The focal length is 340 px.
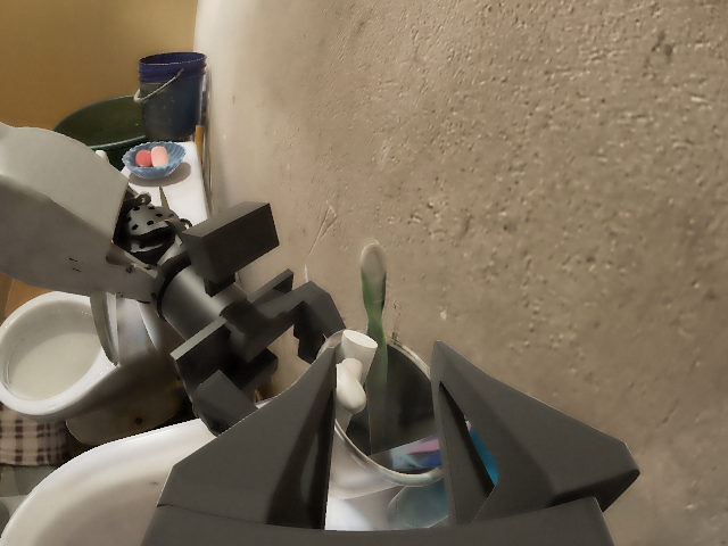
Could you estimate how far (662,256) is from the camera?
80mm

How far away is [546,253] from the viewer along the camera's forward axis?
0.12 metres

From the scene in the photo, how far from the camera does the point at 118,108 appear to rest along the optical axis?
3.401 feet

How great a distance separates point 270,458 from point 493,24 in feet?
0.55

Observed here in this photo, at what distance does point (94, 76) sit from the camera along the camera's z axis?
39.59 inches

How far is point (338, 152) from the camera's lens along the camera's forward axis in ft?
0.80

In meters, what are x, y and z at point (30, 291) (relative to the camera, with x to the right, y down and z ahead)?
(-1.528, 0.086, 1.027)

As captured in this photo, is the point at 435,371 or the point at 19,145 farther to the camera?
the point at 19,145

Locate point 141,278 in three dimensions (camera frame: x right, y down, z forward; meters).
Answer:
(-0.167, 0.004, 0.218)

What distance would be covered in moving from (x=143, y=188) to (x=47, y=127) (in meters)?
1.32

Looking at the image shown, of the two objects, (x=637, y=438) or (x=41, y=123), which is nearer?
(x=637, y=438)

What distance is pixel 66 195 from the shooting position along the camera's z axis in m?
0.16

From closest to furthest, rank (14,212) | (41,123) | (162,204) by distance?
(14,212), (162,204), (41,123)

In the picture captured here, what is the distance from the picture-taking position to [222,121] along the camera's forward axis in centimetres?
64.2

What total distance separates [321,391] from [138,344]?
78.1cm

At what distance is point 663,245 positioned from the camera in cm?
7.9

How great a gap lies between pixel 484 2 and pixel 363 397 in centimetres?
18.7
